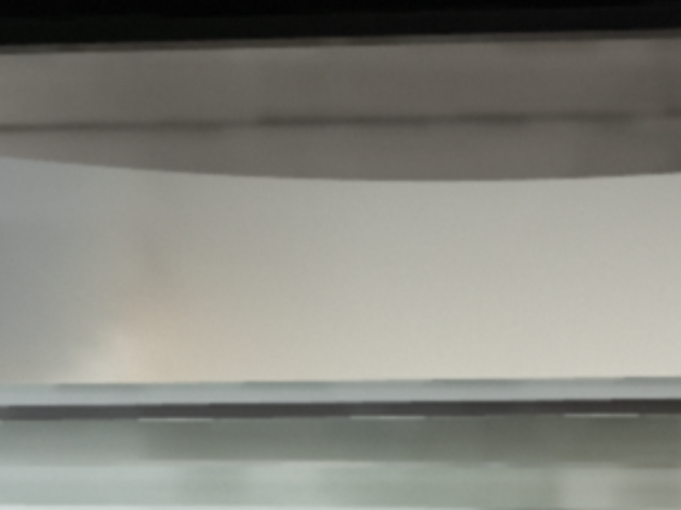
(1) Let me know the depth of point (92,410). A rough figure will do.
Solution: 11 cm
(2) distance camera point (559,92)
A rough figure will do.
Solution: 9 cm
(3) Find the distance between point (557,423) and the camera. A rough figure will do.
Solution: 12 cm
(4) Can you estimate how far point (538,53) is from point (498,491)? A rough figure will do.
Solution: 6 cm
